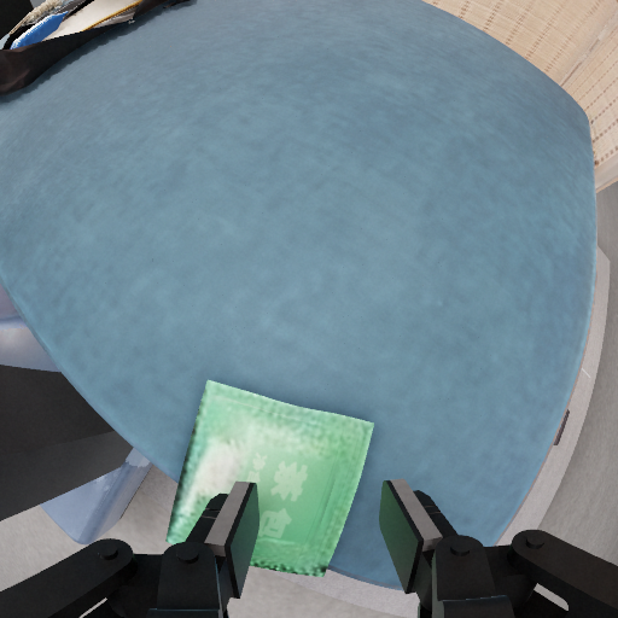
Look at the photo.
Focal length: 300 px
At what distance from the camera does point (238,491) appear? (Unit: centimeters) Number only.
8.1
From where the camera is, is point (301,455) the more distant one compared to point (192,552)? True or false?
True
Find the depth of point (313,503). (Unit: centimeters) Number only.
12.6
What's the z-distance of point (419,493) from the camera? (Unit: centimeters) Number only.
8.3
